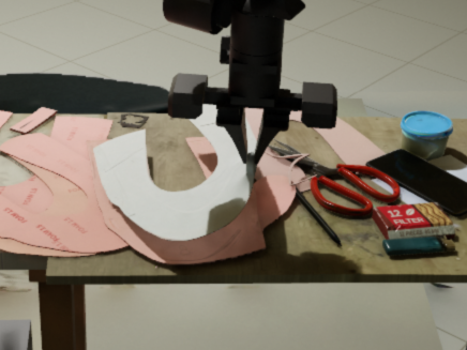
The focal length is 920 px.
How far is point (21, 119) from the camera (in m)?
1.35
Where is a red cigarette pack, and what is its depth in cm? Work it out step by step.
Pixel: (398, 215)
Edges: (374, 221), (450, 220)
Size in the image = √((450 − 374)² + (221 − 220)²) = 76 px
True size ≈ 9.3 cm
Depth = focal length × true size ÷ size in the image = 920 × 9.3 ÷ 76 = 112.6 cm
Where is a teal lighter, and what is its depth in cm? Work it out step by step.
Pixel: (434, 242)
Edges: (383, 247), (454, 243)
Size in the image = √((454 − 383)² + (247 − 243)²) = 71 px
True size ≈ 8.7 cm
Depth = focal length × true size ÷ size in the image = 920 × 8.7 ÷ 71 = 112.7 cm
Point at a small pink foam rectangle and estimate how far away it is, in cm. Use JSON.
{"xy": [29, 121], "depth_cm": 133.1}
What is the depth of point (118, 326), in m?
1.88
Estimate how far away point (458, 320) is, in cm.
196.8
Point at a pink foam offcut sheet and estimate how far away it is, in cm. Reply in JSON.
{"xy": [75, 233], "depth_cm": 108.8}
